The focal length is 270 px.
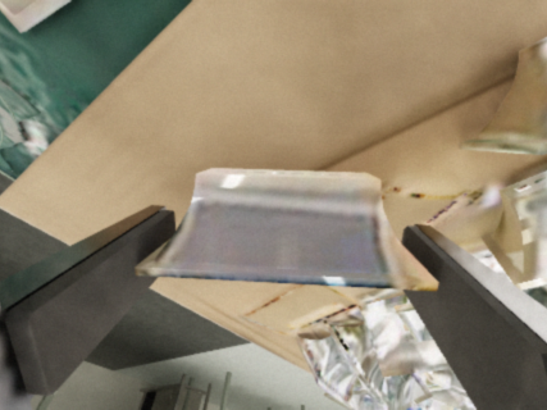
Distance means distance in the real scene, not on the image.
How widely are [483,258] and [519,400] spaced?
0.095 metres

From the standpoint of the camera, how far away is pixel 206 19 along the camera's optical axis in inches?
2.44

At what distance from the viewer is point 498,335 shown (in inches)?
1.43

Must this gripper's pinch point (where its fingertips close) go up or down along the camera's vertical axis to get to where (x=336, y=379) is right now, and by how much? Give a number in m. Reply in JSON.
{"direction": "down", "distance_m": 0.100}

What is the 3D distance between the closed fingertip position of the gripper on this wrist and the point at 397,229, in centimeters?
5.3

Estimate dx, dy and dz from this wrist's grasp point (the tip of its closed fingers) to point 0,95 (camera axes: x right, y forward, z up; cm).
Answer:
(-8.6, 1.0, 4.4)

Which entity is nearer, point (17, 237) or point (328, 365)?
point (328, 365)

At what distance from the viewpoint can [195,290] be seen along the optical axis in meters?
0.149

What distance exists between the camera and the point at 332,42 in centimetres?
6.3

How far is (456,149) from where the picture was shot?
3.06 inches

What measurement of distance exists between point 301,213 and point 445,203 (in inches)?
2.44

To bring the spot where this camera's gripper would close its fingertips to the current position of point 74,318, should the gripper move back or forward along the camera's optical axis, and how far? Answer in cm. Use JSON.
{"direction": "back", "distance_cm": 3.2}

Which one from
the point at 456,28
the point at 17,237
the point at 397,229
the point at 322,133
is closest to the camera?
the point at 456,28

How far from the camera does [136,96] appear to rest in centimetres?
7.6

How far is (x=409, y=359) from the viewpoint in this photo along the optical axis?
13.0 cm

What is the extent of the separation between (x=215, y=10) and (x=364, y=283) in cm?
6.8

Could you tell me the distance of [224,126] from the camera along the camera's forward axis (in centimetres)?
8.0

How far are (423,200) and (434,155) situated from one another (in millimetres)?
18

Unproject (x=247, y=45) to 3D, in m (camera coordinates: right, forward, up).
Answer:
(-0.006, 0.065, 0.038)

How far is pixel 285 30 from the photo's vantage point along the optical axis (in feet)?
0.203

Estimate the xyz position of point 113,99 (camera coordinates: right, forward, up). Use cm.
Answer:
(-4.5, 7.8, 3.0)

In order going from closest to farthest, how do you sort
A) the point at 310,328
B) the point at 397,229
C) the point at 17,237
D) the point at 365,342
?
the point at 397,229
the point at 365,342
the point at 310,328
the point at 17,237

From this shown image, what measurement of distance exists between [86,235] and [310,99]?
114 millimetres

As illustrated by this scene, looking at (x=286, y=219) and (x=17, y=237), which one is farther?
(x=17, y=237)

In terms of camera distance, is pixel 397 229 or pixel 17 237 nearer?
pixel 397 229

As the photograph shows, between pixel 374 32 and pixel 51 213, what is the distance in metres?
0.134

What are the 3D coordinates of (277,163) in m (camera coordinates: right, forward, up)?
(0.001, 0.087, 0.014)
